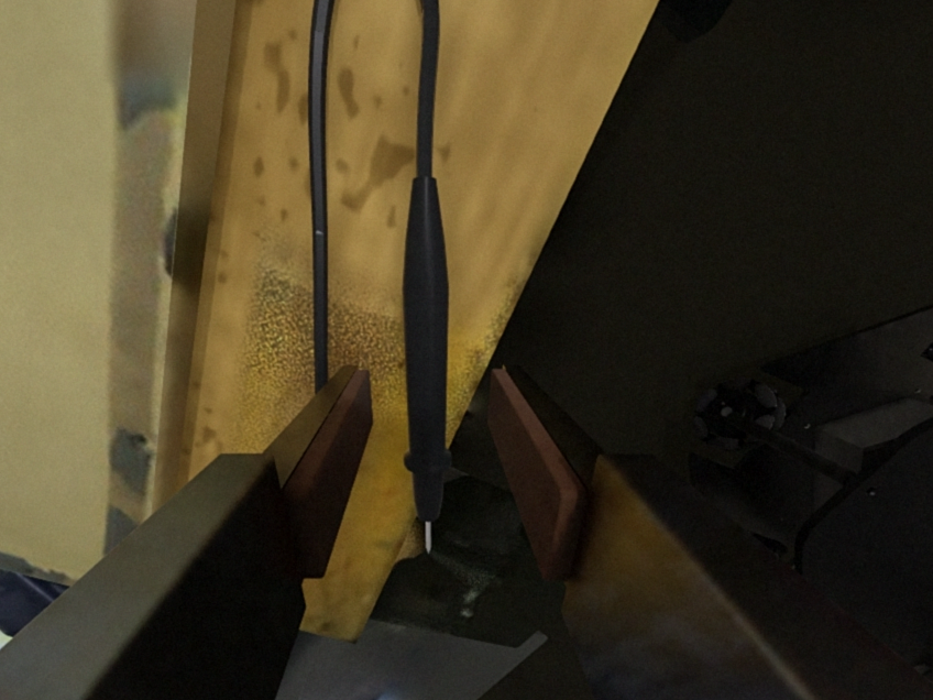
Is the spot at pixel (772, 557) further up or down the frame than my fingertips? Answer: down
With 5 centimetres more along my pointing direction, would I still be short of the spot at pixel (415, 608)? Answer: yes
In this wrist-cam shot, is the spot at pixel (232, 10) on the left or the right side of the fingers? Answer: left
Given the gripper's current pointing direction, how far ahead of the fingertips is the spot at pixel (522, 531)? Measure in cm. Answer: 12.0 centimetres
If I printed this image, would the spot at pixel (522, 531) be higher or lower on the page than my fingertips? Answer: lower
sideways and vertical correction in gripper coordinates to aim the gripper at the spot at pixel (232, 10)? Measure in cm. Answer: 3.8 centimetres left, 7.5 centimetres up
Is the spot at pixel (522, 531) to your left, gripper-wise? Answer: no
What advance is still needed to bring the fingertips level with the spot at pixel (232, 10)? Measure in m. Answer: 0.007 metres
